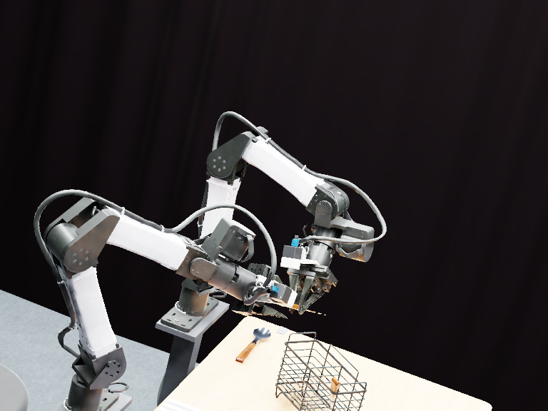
Estimate the camera's range to the utensil seen at (243, 354). Reply in plain English. Answer: It's about 9.8 feet away.
Estimate the camera's range to the black wire basket seen at (300, 382). Reply in plain English. Answer: It's about 9.4 feet away.
Estimate the camera's range to point (473, 38). Reply in plain English. Answer: It's about 12.5 feet away.
Estimate the camera's range to point (121, 199). Reply in plain English. Answer: It's about 14.0 feet away.
Estimate the camera's range to point (352, 29). Reply in plain English. Answer: It's about 12.8 feet away.
Estimate the camera's range to point (238, 10). Reply in plain English. Answer: It's about 13.0 feet away.
Estimate the distance that separates point (121, 199) and the black wire basket seen at (300, 382). Reply in plain English. Answer: The distance is about 5.0 feet.
the depth at point (452, 28)? Reply in plain English. Answer: I'd say 12.6 feet.
